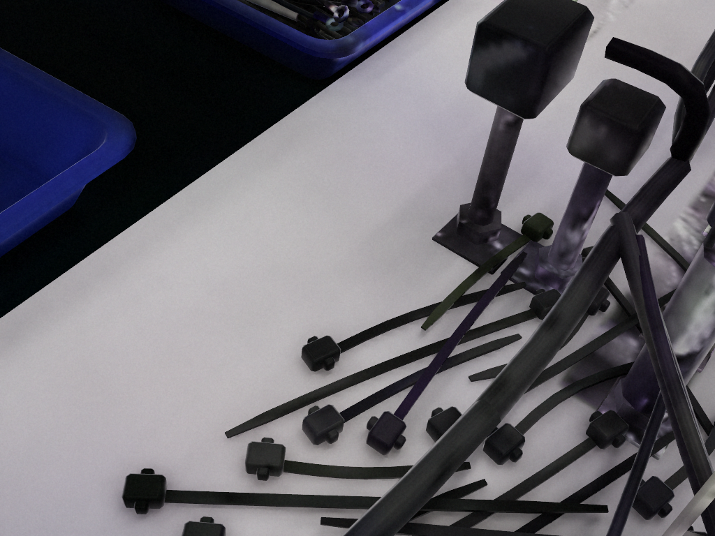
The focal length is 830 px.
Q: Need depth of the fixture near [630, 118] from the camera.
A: 212 mm
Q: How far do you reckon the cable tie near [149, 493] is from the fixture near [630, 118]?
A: 150 mm
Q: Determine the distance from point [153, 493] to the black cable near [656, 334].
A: 120 mm
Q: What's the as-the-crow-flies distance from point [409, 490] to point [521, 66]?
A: 116 mm
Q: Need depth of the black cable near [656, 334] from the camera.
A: 180 mm
